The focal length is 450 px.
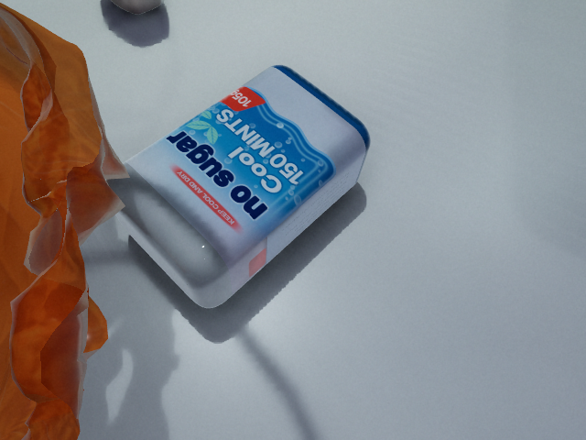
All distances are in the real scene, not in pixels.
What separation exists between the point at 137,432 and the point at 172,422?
0.49 inches

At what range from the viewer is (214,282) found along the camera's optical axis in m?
0.154

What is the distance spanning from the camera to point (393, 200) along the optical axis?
213 millimetres

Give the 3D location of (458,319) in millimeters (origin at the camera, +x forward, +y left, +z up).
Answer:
(188, -68, -41)

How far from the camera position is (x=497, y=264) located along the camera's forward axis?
20.1 cm

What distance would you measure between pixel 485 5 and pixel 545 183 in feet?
0.425

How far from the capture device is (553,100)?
249mm

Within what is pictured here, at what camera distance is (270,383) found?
0.172 metres

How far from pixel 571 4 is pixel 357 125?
0.687 feet

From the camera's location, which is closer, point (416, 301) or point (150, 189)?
point (150, 189)

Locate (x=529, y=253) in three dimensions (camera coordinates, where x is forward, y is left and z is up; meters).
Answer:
(0.204, -0.106, -0.015)

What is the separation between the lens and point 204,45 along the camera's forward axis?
0.831ft

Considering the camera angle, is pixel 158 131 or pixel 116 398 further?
pixel 158 131

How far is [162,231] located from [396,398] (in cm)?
10.6

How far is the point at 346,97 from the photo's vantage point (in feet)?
0.792

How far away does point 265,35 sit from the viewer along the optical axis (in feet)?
0.852

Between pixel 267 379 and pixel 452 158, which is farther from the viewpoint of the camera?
pixel 452 158
